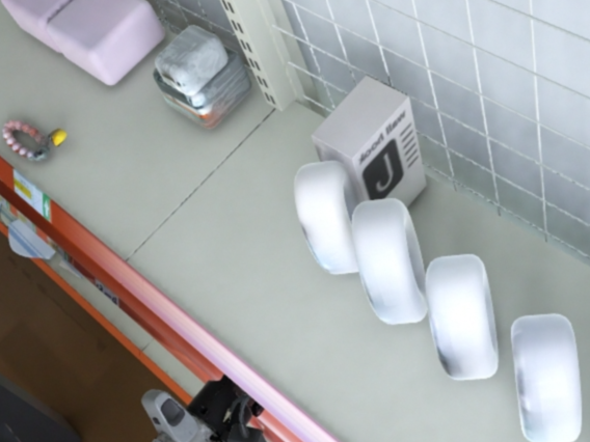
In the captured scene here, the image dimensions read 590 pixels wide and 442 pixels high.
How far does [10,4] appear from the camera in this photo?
126.2 cm

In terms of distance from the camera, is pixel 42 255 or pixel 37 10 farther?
pixel 42 255

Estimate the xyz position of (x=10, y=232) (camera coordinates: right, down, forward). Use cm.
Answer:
(-94.3, 4.0, 278.0)

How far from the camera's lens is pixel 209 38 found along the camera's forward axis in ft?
3.394

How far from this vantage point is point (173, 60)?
1.030 meters

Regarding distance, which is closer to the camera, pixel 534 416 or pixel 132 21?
pixel 534 416

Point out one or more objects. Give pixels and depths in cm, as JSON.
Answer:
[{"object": "glossy white ring", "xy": [379, 242], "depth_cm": 76.5}, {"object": "grey translucent container", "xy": [230, 80], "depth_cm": 108.2}, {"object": "pink boxes", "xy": [97, 21], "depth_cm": 118.0}, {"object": "white printed box", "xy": [387, 159], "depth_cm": 88.1}]

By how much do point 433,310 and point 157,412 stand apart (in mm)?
441

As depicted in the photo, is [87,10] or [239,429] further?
[87,10]

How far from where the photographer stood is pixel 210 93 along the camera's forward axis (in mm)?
1067

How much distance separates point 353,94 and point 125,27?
1.446ft

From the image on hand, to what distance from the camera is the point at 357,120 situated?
0.853 metres

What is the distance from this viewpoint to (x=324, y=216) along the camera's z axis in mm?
813

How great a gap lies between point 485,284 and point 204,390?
43.7cm

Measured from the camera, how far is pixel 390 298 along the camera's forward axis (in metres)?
0.792

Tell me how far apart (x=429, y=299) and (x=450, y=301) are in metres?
0.018

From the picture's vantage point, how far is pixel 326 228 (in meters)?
0.820

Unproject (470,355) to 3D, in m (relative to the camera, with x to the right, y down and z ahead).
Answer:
(0.154, 0.119, 0.745)
